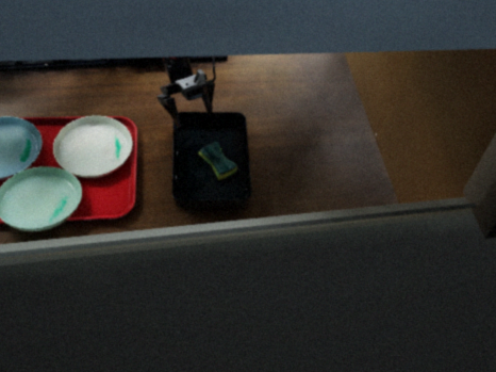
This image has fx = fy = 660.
The white plate at x=80, y=145 is roughly 0.6 feet across.
